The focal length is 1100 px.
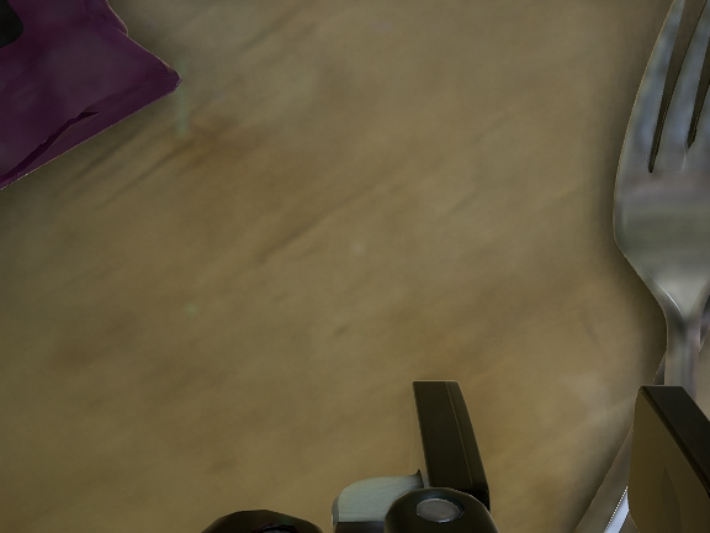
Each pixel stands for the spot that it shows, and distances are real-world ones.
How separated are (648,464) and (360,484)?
0.047 m

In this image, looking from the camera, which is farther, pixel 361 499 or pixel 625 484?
pixel 625 484

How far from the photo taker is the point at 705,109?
203 mm

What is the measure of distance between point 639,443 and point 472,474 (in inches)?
1.62

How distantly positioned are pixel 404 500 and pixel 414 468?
0.035m

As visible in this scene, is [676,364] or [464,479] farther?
[676,364]

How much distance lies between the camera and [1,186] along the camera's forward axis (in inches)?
7.46

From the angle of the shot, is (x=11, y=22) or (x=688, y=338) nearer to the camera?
(x=11, y=22)

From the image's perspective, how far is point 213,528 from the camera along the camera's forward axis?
0.118 metres

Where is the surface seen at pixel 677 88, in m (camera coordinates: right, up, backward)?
(0.059, 0.032, -0.199)

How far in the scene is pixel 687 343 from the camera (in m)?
0.216

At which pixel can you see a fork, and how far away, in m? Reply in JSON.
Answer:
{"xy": [684, 260], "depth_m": 0.217}

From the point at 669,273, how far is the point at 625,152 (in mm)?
27

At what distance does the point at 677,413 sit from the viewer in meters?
0.155

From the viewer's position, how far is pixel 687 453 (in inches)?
5.63

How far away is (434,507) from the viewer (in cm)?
12.2

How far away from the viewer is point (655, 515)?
0.513ft

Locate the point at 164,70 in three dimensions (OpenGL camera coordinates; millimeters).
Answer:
(-32, 33, -186)
